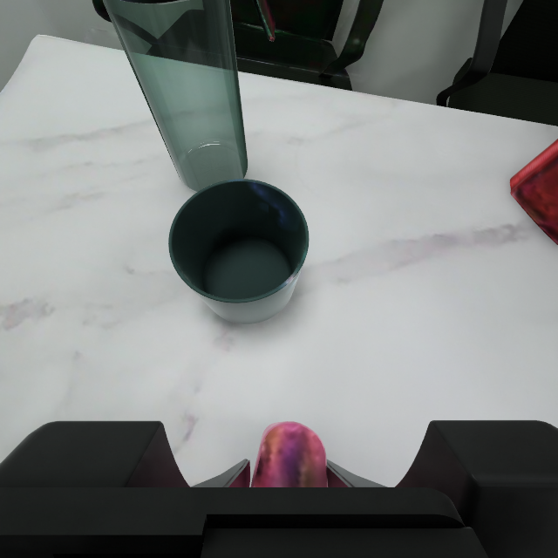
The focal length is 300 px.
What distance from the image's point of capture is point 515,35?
730mm

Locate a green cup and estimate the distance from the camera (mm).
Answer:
[261, 224], 268 mm

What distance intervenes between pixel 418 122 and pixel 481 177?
97 mm

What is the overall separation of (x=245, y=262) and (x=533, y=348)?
0.868 ft

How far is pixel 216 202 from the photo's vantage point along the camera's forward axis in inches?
9.24

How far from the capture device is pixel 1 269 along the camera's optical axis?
0.919 ft

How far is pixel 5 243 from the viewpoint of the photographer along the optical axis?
290 mm

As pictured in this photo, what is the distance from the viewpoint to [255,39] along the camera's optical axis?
2.833 ft

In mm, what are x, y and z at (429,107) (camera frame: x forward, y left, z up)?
(366, -182, 208)

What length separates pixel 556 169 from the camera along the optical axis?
10.78 inches

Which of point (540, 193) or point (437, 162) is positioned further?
point (437, 162)

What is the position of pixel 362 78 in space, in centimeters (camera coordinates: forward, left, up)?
(108.1, -29.8, 72.0)

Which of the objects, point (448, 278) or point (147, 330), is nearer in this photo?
point (147, 330)

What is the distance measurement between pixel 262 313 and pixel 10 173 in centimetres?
31.7

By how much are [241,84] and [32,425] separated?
40.9 centimetres

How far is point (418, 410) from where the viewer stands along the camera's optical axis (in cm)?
24.3

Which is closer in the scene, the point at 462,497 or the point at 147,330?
the point at 462,497

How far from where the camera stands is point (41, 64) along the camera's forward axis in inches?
15.00
